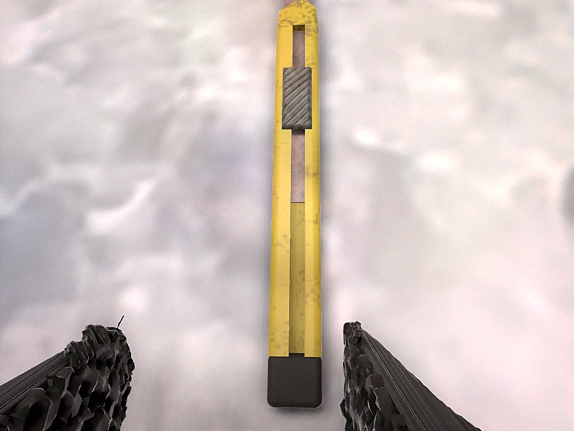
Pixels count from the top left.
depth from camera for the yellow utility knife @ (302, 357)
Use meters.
Estimated at 0.110 meters.

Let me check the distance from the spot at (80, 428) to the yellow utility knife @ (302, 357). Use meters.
~0.053 meters

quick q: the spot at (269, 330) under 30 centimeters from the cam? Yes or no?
Yes.

